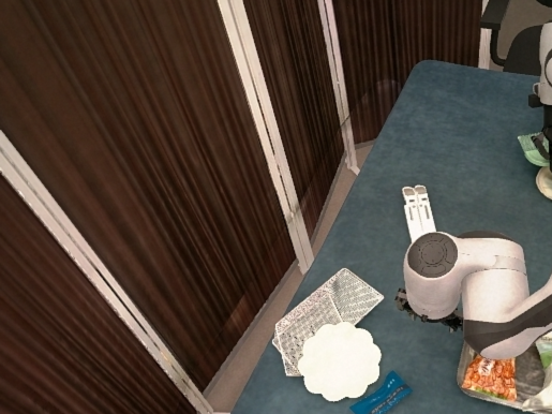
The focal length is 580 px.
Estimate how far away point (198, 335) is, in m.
1.751
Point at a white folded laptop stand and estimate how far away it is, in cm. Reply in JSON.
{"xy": [416, 197], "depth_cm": 145.7}
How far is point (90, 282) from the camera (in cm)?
127.0
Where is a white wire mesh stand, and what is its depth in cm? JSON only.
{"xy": [287, 327], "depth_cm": 128.1}
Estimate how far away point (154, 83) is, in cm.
128.3
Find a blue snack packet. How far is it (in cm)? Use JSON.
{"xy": [398, 389], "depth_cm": 115.1}
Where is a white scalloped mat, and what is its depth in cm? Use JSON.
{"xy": [332, 361], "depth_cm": 121.9}
